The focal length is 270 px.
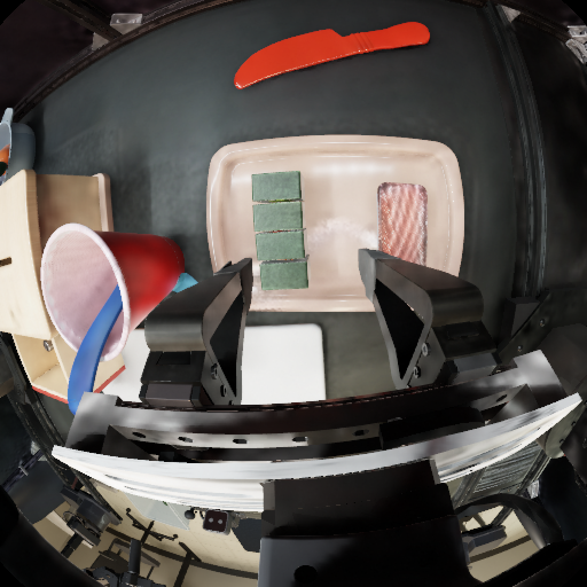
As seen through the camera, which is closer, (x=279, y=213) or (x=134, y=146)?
(x=279, y=213)

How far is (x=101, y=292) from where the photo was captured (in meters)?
0.204

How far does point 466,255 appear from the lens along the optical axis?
0.222 m

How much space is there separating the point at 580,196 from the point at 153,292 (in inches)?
17.93

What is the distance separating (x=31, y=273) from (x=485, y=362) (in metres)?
0.286

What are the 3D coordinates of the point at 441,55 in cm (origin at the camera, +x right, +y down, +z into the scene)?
(14.4, -23.1, 16.6)

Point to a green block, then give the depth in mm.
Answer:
[281, 214], 192 mm

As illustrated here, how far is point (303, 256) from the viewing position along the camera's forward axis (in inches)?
7.83

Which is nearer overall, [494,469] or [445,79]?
[445,79]

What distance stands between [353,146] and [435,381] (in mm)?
190

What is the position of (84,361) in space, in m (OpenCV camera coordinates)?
(-0.146, 0.048, 0.148)

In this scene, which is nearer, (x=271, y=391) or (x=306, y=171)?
(x=306, y=171)

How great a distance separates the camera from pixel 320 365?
10.23 inches

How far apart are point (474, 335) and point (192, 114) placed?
27.8 centimetres

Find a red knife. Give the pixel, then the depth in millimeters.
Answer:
(272,55), 184 millimeters

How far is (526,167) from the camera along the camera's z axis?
18.1 cm

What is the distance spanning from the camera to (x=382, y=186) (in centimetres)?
17.9

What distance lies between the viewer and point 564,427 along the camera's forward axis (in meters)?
0.141

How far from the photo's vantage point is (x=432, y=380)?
0.241 feet
